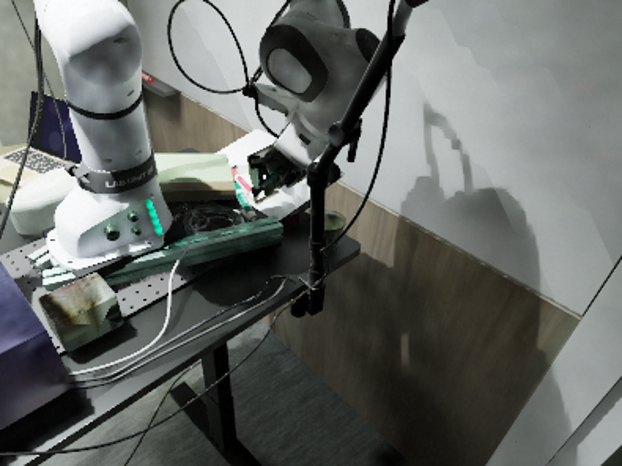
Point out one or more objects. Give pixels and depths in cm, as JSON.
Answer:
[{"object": "small box", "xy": [81, 325], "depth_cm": 62.5}]

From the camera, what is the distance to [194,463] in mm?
1479

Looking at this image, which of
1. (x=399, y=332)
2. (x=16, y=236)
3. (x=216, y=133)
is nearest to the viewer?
(x=16, y=236)

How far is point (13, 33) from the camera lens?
5.220ft

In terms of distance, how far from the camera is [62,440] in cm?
53.4

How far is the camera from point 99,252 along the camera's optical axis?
2.424ft

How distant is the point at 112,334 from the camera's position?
0.682m

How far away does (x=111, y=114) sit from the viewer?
643 mm

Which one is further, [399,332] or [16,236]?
[399,332]

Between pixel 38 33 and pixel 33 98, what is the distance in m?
1.110

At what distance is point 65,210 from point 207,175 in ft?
1.032

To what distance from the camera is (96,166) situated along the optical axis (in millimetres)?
698

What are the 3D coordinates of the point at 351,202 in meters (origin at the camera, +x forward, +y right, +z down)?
(1.281, 0.097, -0.076)

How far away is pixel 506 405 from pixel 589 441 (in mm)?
175

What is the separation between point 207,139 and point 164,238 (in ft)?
3.441

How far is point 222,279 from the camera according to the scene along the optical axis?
31.77 inches

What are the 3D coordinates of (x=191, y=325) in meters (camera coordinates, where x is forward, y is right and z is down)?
(0.711, -0.201, 0.153)
